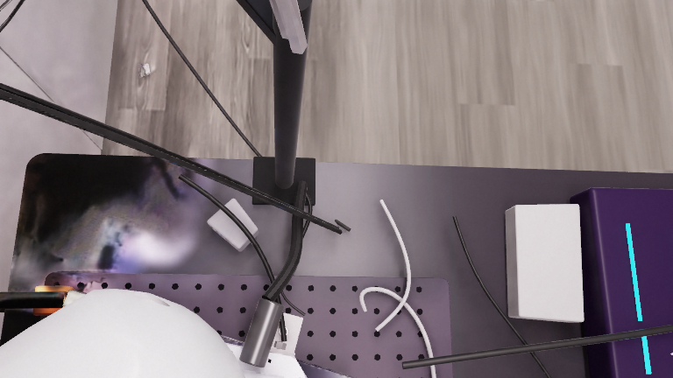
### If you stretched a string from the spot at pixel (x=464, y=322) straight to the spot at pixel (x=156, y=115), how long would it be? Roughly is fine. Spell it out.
four feet

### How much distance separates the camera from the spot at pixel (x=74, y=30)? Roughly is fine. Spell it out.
four feet

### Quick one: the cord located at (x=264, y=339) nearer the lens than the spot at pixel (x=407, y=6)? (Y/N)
Y

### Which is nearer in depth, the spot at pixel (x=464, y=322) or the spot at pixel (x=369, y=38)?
the spot at pixel (x=464, y=322)

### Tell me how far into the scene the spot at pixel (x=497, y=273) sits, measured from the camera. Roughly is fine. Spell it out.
two feet

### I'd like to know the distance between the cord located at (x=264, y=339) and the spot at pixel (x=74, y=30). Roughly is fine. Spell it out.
three feet

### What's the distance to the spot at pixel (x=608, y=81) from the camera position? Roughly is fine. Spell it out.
six feet

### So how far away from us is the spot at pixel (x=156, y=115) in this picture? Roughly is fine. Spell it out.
five feet

